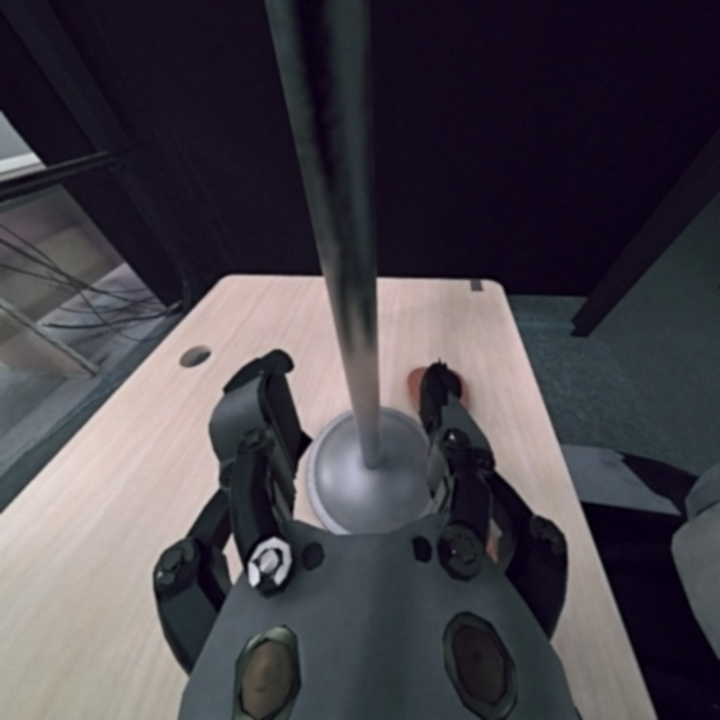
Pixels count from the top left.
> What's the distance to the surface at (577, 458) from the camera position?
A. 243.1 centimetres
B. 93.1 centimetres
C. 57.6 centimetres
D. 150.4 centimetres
C
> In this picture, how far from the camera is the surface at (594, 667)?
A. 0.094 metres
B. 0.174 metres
B
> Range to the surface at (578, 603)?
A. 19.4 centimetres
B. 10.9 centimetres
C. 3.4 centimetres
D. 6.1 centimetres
A
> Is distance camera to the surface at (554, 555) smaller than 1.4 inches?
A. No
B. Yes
A
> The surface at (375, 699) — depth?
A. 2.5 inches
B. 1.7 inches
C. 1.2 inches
B
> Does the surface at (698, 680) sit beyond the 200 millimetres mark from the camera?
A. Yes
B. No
A
